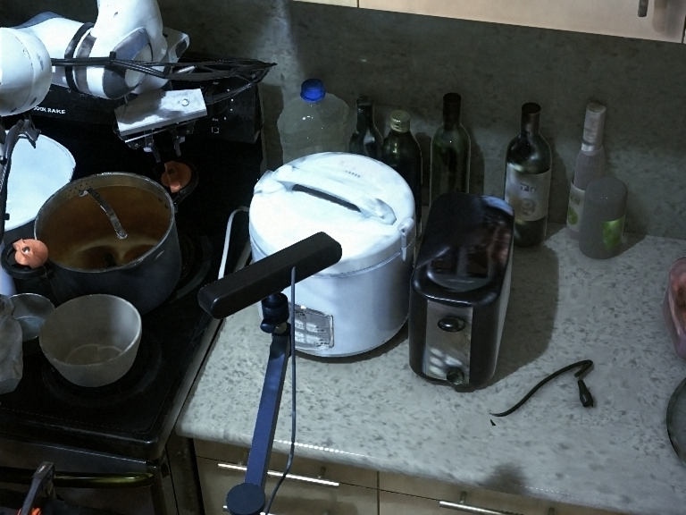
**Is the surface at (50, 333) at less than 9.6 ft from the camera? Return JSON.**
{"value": true}

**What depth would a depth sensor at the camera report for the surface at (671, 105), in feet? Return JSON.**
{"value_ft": 7.0}

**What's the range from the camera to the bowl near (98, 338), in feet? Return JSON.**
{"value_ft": 6.8}

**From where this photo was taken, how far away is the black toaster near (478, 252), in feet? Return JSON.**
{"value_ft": 6.6}

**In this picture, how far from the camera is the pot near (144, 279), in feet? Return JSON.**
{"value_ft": 6.8}

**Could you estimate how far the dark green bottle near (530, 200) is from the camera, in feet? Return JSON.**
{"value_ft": 7.3}

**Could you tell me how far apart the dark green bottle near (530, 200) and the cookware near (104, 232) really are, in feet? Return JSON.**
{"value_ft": 2.4}

